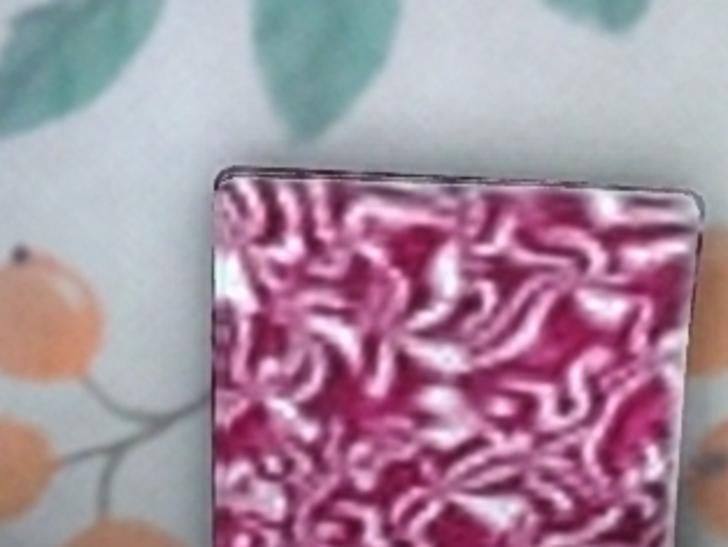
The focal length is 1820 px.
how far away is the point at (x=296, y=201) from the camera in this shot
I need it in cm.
20.9 centimeters
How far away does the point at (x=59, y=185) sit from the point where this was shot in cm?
21.7 centimeters
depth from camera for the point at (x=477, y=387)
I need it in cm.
21.8 centimeters
